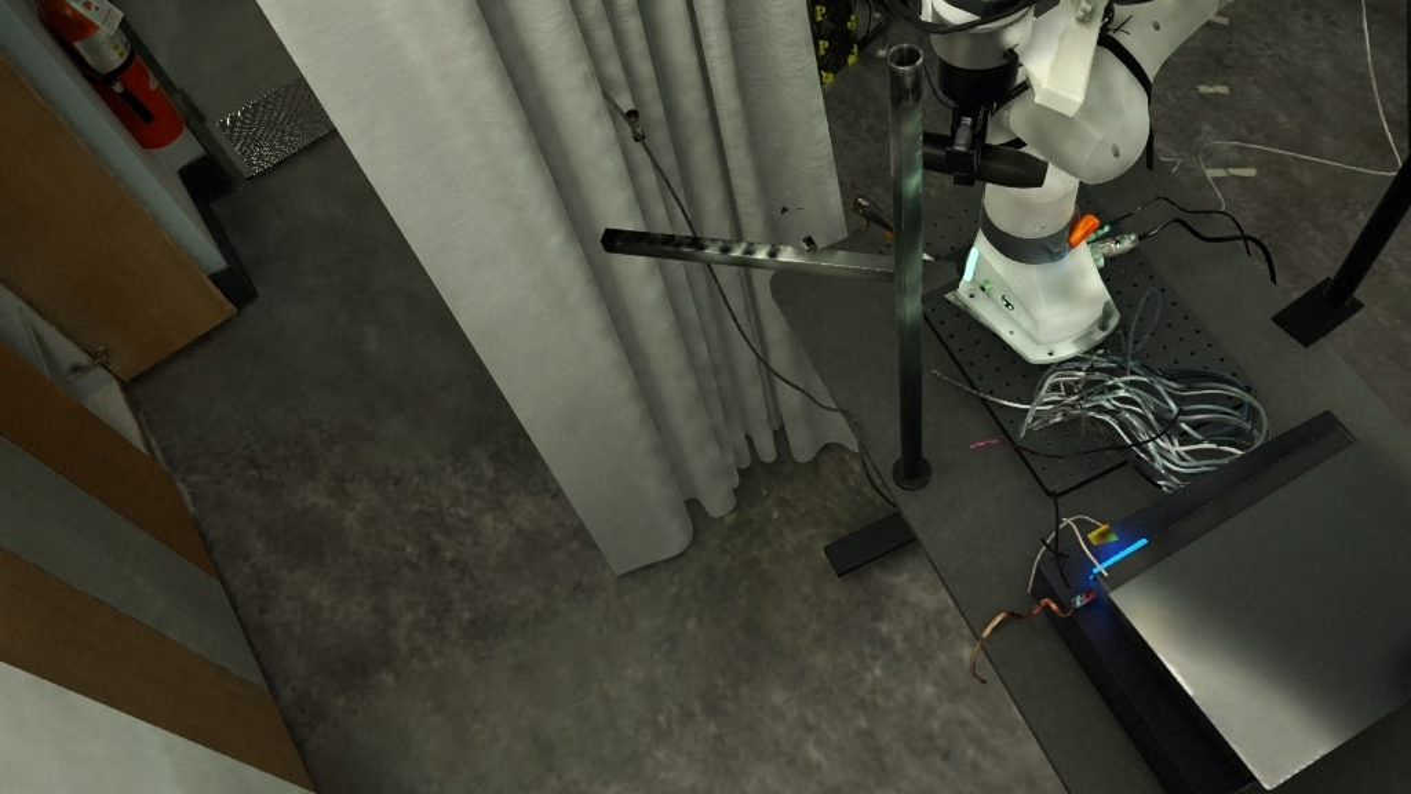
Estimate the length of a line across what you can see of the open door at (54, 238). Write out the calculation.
True size: about 32.7 cm
Endpoints: (6, 283), (119, 180)
Size in pixels = sqrt((119 - 6)^2 + (283 - 180)^2) = 153 px
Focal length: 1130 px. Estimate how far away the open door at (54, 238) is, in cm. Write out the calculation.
Distance = focal length * true size / size in pixels = 1130 * 32.7 / 153 = 241.5 cm
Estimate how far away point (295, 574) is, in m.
2.601
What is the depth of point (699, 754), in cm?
228.6
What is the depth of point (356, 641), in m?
2.501
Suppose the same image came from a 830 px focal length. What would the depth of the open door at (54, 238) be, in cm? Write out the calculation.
Distance = focal length * true size / size in pixels = 830 * 32.7 / 153 = 177.4 cm
